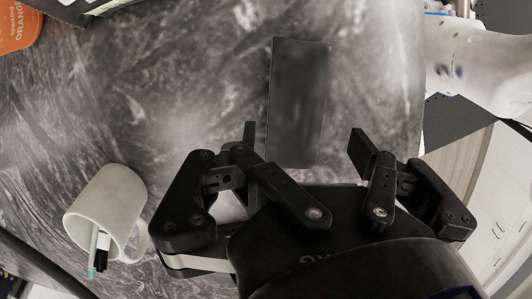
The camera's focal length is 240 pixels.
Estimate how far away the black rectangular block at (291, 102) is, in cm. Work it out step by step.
True span ≈ 4.9 cm
Edge pixels: (268, 100), (324, 107)
Span in the image = √((324 - 268)² + (107 - 100)²) = 56 px
Depth = focal length · true span / span in the image = 240 · 4.9 / 56 = 21.0 cm
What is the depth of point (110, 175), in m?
0.239
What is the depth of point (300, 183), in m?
0.103
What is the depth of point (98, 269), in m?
0.204
